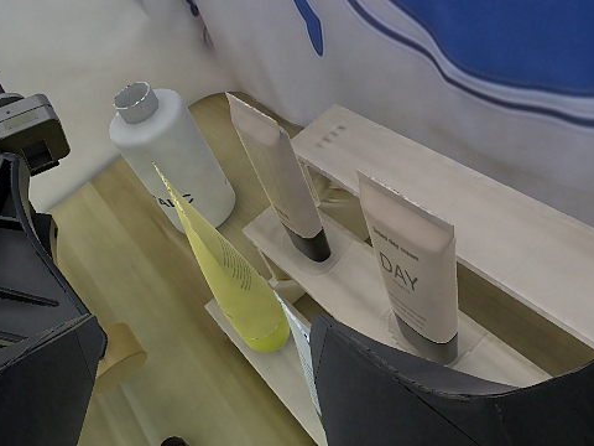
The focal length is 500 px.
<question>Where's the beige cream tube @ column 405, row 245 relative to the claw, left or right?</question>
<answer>Right.</answer>
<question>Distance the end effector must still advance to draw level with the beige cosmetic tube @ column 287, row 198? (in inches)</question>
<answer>Around 4.9 in.</answer>
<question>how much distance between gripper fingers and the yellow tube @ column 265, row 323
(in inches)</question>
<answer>Around 7.0 in.</answer>
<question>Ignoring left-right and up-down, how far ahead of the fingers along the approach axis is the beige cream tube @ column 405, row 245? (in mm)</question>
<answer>Around 47 mm.</answer>
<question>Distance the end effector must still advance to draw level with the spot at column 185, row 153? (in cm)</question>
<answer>Around 26.5 cm.</answer>
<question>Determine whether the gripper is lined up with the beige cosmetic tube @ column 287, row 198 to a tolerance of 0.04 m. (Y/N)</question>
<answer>N.</answer>
